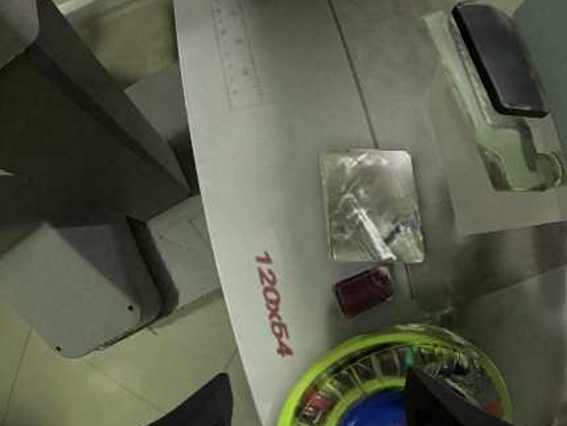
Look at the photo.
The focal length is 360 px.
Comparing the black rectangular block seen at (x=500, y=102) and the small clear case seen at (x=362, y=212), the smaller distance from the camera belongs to the black rectangular block.
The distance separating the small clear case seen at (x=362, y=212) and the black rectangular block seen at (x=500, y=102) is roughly 10.9 cm.
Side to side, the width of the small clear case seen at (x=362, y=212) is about 5.3 cm.
